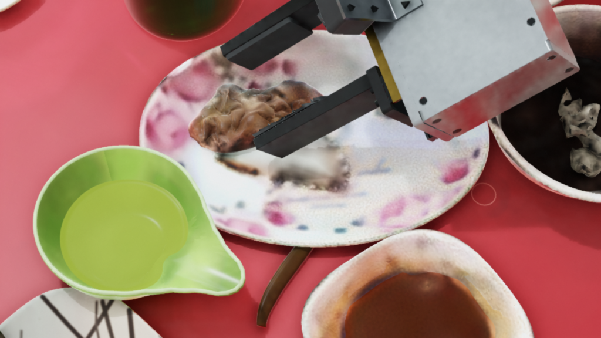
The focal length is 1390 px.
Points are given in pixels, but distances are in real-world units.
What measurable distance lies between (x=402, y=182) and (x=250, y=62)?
11.2 cm

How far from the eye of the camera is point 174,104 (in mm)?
814

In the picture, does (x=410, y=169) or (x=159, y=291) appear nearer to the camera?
(x=159, y=291)

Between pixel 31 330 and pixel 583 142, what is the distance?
0.329 m

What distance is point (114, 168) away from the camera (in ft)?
2.516

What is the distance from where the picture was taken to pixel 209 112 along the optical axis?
808 millimetres

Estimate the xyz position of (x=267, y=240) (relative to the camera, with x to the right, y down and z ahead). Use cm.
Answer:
(-1.8, 4.0, 76.9)

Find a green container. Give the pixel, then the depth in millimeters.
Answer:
[89, 205], 766 millimeters

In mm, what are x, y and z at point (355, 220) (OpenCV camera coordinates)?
(31, 29, 787)

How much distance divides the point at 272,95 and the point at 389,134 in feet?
0.238

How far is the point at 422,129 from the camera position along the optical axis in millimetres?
727

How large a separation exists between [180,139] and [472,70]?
18.8 centimetres

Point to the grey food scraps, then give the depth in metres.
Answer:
[584, 161], 0.792 metres

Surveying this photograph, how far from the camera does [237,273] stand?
0.725m

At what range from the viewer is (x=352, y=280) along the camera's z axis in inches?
29.77

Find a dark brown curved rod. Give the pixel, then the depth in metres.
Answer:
(265, 302), 0.758 metres

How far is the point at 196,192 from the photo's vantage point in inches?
29.37

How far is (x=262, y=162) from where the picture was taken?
802 millimetres

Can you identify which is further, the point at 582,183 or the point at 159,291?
the point at 582,183

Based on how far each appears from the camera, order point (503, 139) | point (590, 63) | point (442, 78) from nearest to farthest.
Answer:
1. point (442, 78)
2. point (503, 139)
3. point (590, 63)
